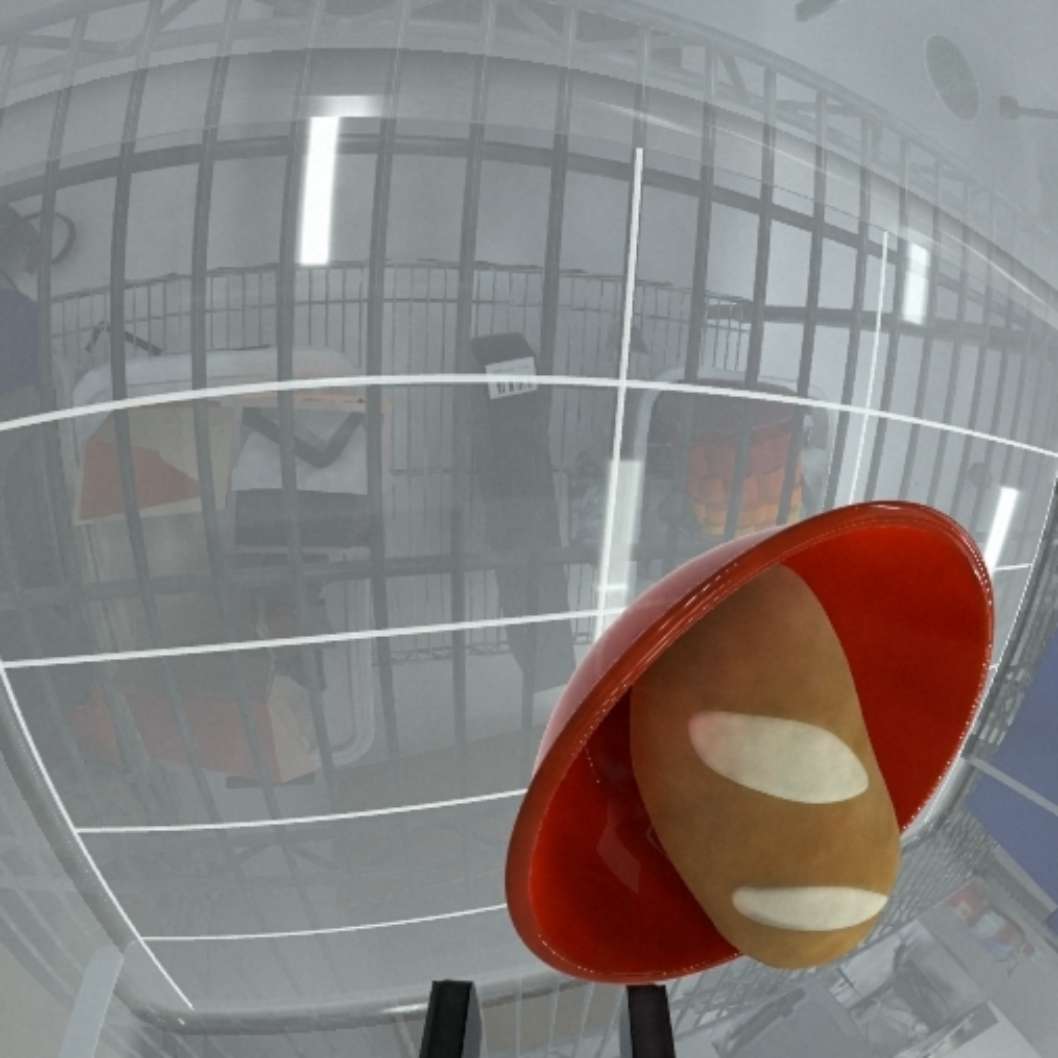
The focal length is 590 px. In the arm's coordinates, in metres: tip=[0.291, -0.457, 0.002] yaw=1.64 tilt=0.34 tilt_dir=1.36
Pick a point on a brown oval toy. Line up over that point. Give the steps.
Brown oval toy: pixel (821, 864)
Where the gripper would land: (512, 910)
Gap right in the image ≈ 0.073 m
Gap up in the image ≈ 0.000 m
Image right, in the arm's axes = (cos(yaw), sin(yaw)) = (cos(1.64), sin(1.64)) = (-0.069, 0.998)
Image up, in the arm's axes = (-sin(yaw), cos(yaw)) = (-0.998, -0.069)
Move = gap right × image right + gap up × image up = 0.073 × (-0.069, 0.998) + 0.000 × (-0.998, -0.069) = (-0.005, 0.073) m
Goal = tip + move = (0.291, -0.457) + (-0.005, 0.073) = (0.286, -0.384) m
Length of the move = √((-0.005)² + 0.073²) = 0.073 m
Lined up before the move (within 0.02 m)? 0.073 ≥ 0.02, so no
